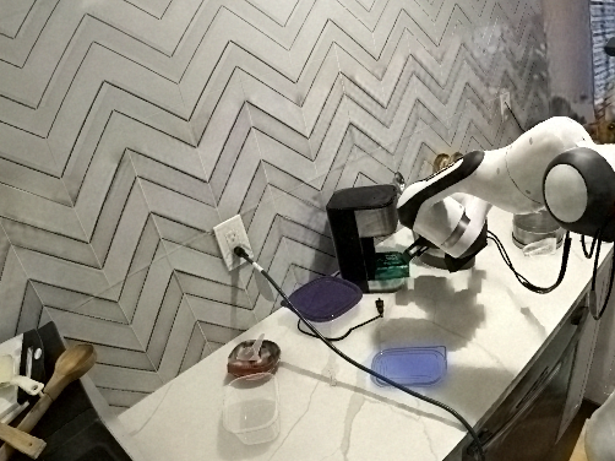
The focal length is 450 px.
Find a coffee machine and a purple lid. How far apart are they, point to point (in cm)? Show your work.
Coffee machine: at (373, 202), depth ~ 106.1 cm
Purple lid: at (315, 296), depth ~ 114.2 cm
Difference in the image plane ~ 26.6 cm
Depth difference = 114.2 - 106.1 = 8.1 cm
Distance = sqrt(difference in the image plane**2 + depth difference**2) = sqrt(26.6**2 + 8.1**2) = 27.8 cm
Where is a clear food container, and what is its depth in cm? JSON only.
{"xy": [243, 396], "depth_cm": 92.4}
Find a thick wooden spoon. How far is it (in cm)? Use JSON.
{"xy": [67, 370], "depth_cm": 58.5}
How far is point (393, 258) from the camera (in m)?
1.18
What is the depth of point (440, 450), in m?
0.75
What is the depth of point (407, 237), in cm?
141.3
